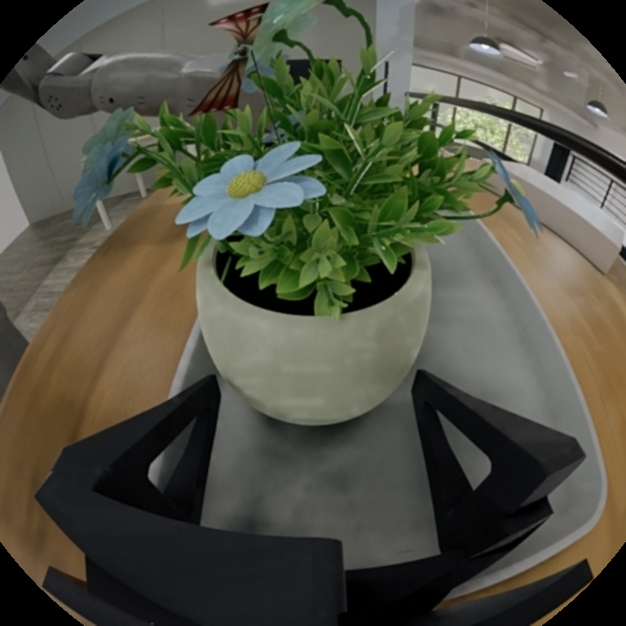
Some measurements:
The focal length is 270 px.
Input: distance camera the potted plant at pixel (348, 293)
Output: 8.4 cm
Input: I want the depth gap: how far behind point (306, 118) is point (205, 469)?
Output: 2.5 cm
Input: what is distance between point (75, 339) and the potted plant at pixel (348, 293)
Output: 24.9 cm
